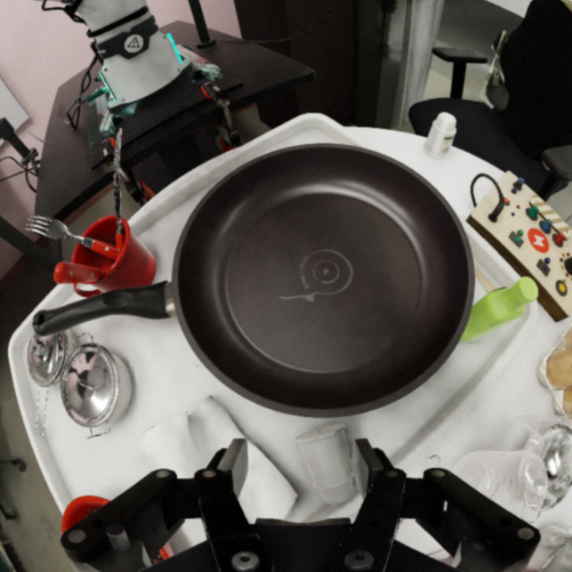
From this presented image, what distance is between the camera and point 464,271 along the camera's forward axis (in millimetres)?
256

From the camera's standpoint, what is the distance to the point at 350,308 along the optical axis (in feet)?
0.999

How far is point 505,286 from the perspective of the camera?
11.24 inches

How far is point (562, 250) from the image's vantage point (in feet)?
0.910

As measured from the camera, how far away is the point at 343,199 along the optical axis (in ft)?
1.194

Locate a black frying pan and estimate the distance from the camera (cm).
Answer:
(281, 264), 33.5 cm

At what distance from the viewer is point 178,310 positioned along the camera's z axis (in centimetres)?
27.1

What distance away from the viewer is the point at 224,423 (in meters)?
0.259

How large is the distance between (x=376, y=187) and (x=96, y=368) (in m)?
0.407

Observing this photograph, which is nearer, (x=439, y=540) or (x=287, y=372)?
(x=439, y=540)

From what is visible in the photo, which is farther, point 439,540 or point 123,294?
point 123,294

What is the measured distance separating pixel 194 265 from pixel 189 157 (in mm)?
346

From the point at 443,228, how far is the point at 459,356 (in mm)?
144

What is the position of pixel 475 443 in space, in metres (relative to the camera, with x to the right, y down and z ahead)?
(0.203, 0.169, 0.235)

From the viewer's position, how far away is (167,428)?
8.33 inches

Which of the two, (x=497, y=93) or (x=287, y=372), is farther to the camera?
(x=497, y=93)

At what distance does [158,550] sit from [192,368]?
0.242 meters

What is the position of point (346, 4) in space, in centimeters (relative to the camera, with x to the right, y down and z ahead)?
(22.5, -115.7, 78.0)
